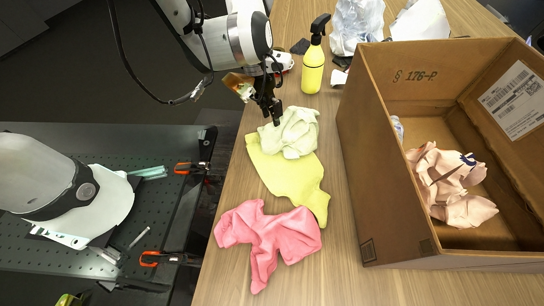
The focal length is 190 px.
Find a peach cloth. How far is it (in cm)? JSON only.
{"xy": [453, 170], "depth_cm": 42.1}
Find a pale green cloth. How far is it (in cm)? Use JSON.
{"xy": [297, 131], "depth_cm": 58.1}
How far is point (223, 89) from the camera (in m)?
1.93
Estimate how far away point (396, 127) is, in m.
0.56
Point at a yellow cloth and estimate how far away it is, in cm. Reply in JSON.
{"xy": [276, 170], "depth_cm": 58.2}
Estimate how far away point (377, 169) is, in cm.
36.9
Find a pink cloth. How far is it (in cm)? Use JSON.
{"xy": [286, 233], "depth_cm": 44.3}
